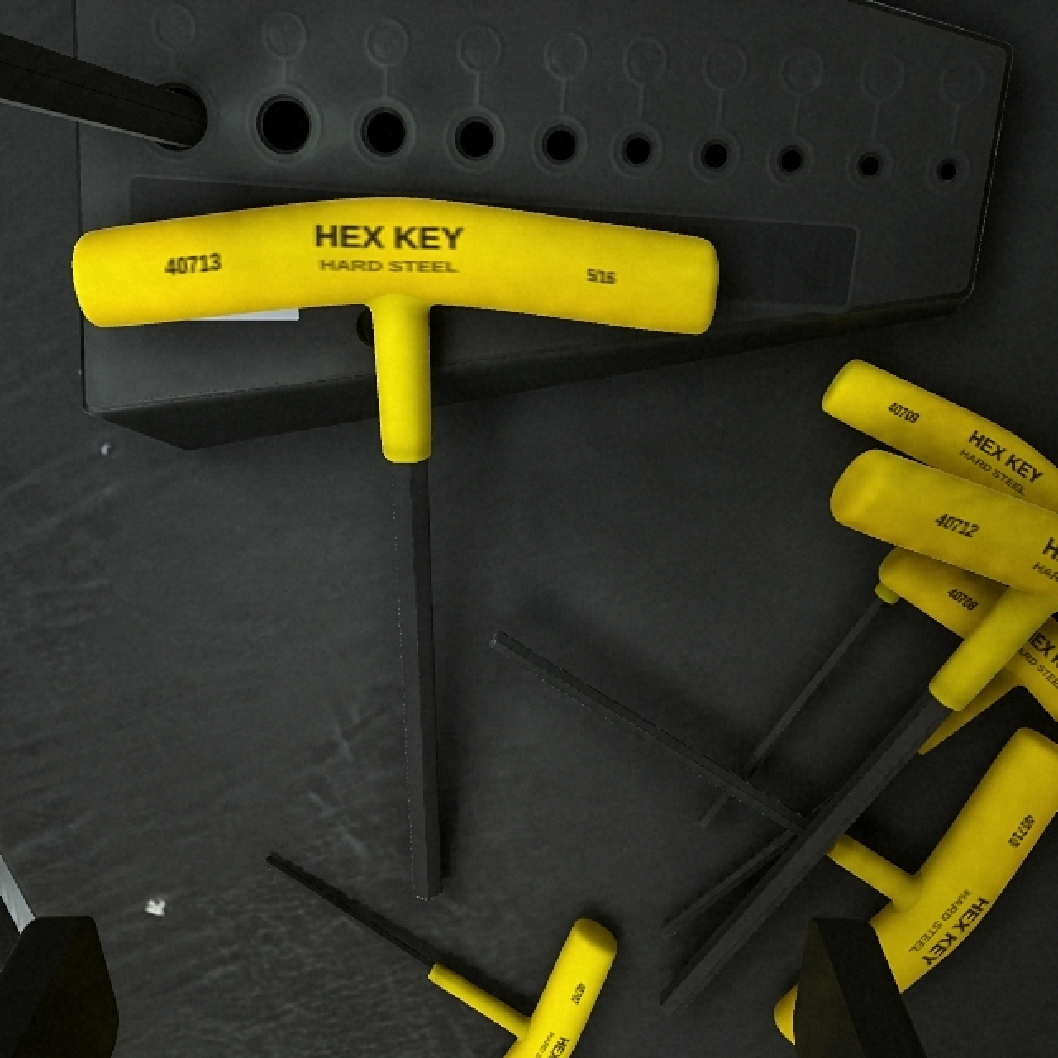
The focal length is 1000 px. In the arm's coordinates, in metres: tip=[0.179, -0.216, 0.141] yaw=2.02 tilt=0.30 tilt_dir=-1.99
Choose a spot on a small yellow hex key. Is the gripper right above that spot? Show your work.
Small yellow hex key: at (587, 959)
Where the gripper would land: (589, 604)
Offset right in the picture ~ 0.002 m
Offset up in the picture ~ -0.097 m
Picture right, in the arm's axes = (cos(yaw), sin(yaw)) = (cos(2.02), sin(2.02)) = (-0.434, 0.901)
Picture up, in the arm's axes = (-sin(yaw), cos(yaw)) = (-0.901, -0.434)
Move = offset right * picture right + offset up * picture up = 0.002 * (-0.434, 0.901) + (-0.097) * (-0.901, -0.434) = (0.087, 0.044) m
New position = tip + move = (0.179, -0.216) + (0.087, 0.044) = (0.266, -0.172) m
Distance to move = sqrt(0.087**2 + 0.044**2) = 0.097 m
Lined up (within 0.02 m)? 0.097 >= 0.02, so no
